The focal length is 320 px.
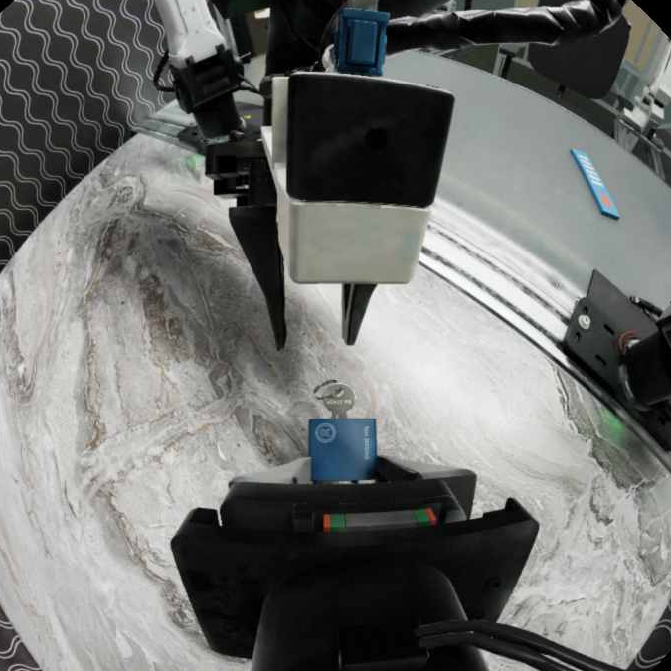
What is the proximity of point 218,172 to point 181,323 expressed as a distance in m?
0.199

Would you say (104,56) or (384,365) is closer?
(384,365)

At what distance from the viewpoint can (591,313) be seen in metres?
0.246

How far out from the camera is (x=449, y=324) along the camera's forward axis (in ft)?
0.869

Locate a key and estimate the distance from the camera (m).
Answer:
(349, 393), 0.179 m

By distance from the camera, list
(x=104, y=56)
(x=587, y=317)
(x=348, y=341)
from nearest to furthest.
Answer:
1. (x=348, y=341)
2. (x=587, y=317)
3. (x=104, y=56)

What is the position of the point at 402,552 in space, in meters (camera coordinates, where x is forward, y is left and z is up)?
(0.065, -0.017, -0.053)

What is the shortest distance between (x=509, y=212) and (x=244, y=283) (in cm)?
30.1

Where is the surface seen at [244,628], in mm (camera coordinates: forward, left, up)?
(66, 27, -91)

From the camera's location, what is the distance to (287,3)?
9.3 centimetres

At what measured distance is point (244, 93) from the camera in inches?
18.42

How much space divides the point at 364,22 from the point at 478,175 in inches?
14.44

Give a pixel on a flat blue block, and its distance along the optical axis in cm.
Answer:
(587, 170), 33.8 cm

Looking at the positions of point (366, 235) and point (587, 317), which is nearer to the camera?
point (366, 235)

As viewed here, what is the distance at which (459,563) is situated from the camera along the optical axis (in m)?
0.066

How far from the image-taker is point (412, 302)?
0.902 ft

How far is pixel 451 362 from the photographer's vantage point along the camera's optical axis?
251mm

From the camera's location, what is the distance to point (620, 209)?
1.045 ft

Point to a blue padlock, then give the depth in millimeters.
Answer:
[353, 439], 163 millimeters

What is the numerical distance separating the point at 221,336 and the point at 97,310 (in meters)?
0.175
